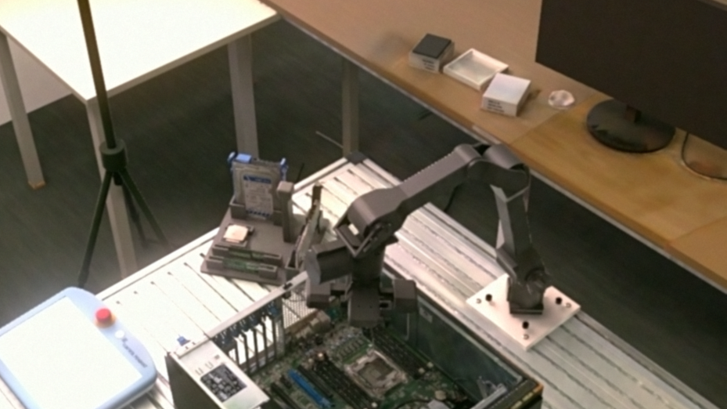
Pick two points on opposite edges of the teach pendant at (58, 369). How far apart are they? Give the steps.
Actual size ~ 23.0 cm
Edges: (16, 397), (126, 326)
Size in pixels = sqrt((126 - 16)**2 + (397 - 326)**2) = 131 px
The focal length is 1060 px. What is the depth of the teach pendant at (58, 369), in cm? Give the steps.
Depth = focal length * actual size / size in pixels = 1060 * 23.0 / 131 = 186.1 cm
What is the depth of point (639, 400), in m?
1.878
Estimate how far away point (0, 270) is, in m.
3.333
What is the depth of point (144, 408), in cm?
188.8
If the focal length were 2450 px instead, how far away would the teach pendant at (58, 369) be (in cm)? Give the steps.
Depth = focal length * actual size / size in pixels = 2450 * 23.0 / 131 = 430.2 cm
